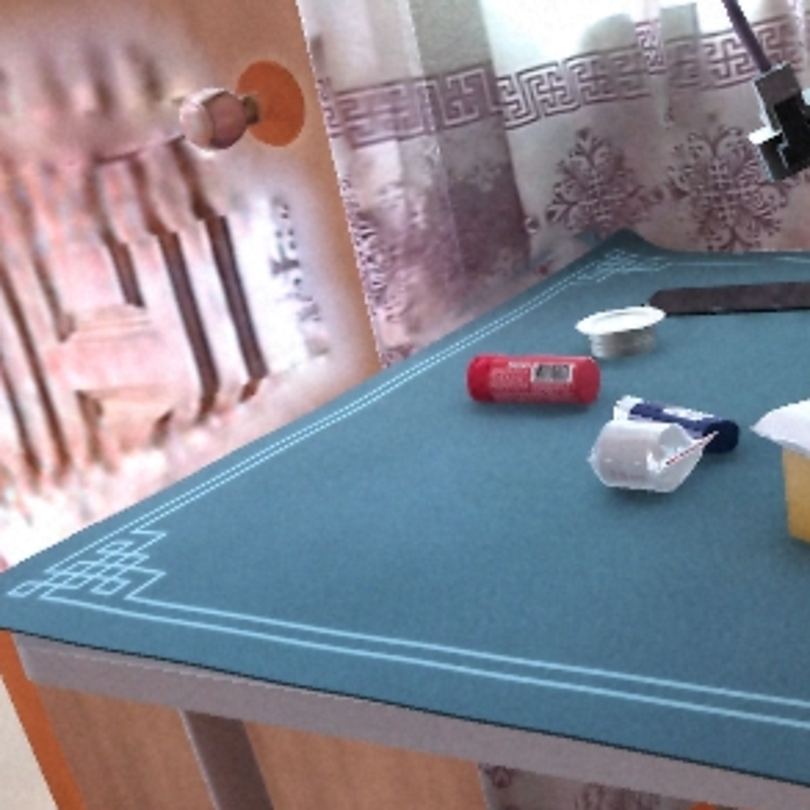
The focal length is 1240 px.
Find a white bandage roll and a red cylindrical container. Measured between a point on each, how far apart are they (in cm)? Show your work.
White bandage roll: pixel (662, 449), depth ≈ 65.8 cm
Red cylindrical container: pixel (545, 374), depth ≈ 84.0 cm
Offset across the image ≈ 8.3 cm
Depth offset = 84.0 - 65.8 = 18.2 cm
Distance = √(offset across the image² + depth offset²) = √(8.3² + 18.2²) = 20.0 cm
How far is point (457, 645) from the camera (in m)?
0.553
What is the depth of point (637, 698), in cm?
48.6
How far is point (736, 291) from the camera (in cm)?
105.7
